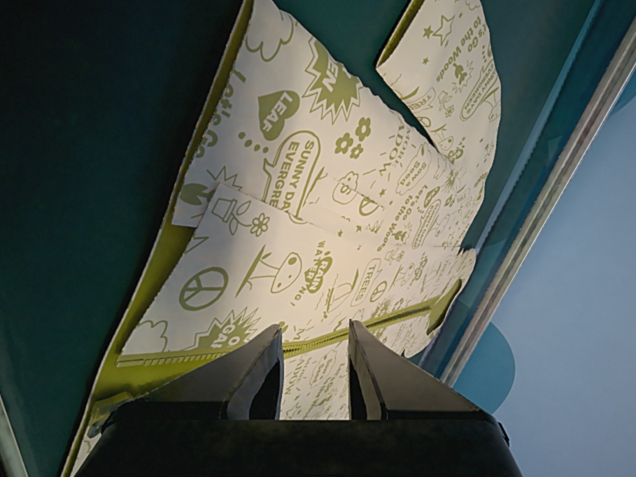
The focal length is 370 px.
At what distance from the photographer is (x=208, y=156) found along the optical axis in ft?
0.55

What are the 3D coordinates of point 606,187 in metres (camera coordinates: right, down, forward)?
(0.460, -0.080, 0.583)

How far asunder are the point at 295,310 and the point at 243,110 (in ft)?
0.54

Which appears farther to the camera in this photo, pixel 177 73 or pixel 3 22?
pixel 177 73

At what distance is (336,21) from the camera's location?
203mm

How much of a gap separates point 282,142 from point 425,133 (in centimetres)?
19.3

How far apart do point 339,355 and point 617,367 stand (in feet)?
1.83

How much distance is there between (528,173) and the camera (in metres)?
0.66

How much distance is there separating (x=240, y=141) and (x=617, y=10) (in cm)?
65.8

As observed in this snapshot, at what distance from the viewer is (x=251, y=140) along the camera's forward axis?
0.18m

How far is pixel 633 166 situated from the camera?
0.56m

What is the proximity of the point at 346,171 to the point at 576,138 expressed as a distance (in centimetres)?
49.0

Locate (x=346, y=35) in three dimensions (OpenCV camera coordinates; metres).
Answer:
(0.016, -0.114, 0.213)

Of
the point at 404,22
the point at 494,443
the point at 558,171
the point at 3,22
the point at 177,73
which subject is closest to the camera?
the point at 494,443

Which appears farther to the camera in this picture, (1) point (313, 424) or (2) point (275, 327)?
(2) point (275, 327)

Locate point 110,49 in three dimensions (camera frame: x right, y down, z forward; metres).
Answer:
(-0.072, -0.066, 0.134)

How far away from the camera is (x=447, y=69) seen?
291mm

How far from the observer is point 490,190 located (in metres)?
0.62

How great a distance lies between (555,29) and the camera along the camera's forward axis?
47.0 centimetres

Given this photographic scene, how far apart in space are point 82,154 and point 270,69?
3.23 inches

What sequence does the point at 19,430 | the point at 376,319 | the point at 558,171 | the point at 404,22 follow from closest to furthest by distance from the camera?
the point at 19,430 → the point at 404,22 → the point at 376,319 → the point at 558,171

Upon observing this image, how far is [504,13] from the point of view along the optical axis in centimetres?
34.5

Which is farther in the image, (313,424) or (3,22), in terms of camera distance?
(3,22)
